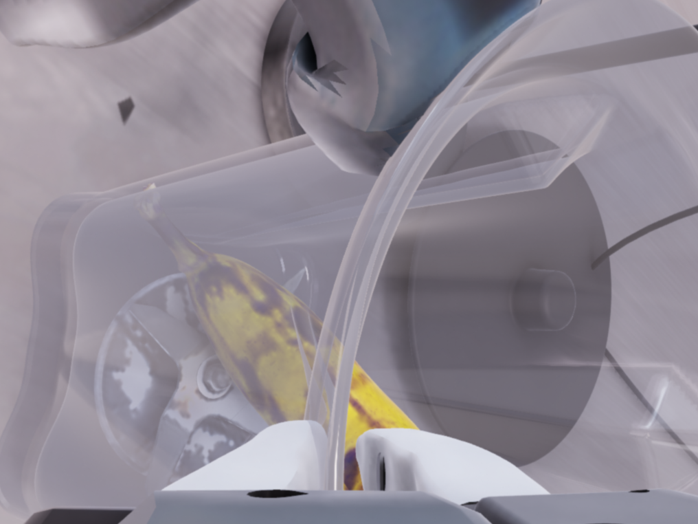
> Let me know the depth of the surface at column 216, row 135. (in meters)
About 0.345 m from the camera.
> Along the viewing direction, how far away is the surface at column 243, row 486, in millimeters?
I'd say 101 mm.
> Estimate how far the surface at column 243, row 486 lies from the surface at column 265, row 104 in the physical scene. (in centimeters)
approx 27.3 cm
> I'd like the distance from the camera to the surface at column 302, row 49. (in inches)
Looks like 5.6 in.
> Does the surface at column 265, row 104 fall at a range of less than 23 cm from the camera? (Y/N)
N
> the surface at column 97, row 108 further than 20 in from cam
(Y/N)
N
